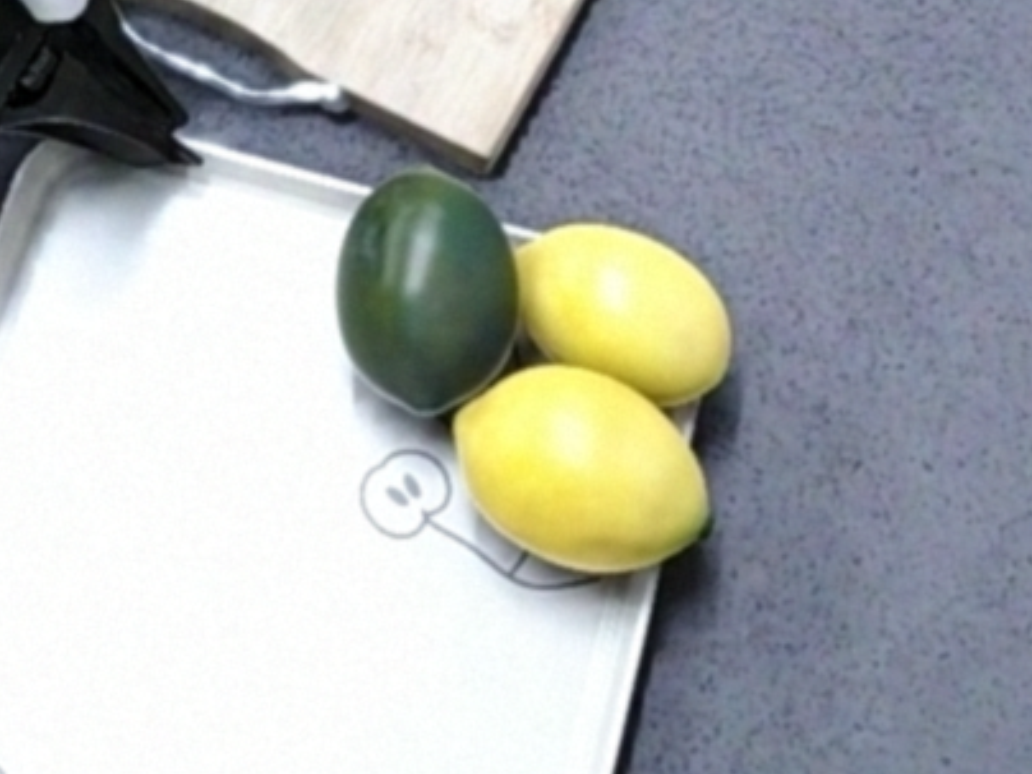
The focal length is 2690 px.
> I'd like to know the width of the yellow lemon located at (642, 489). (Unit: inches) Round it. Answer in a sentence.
A grasp on the yellow lemon located at (642, 489) requires a jaw opening of about 3in.
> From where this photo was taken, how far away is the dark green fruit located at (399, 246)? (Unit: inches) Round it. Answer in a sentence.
Relative to the camera, the dark green fruit located at (399, 246) sits at a depth of 36in.
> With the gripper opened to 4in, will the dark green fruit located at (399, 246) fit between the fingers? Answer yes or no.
yes
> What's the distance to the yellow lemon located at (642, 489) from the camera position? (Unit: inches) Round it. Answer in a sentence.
Relative to the camera, the yellow lemon located at (642, 489) sits at a depth of 35in.
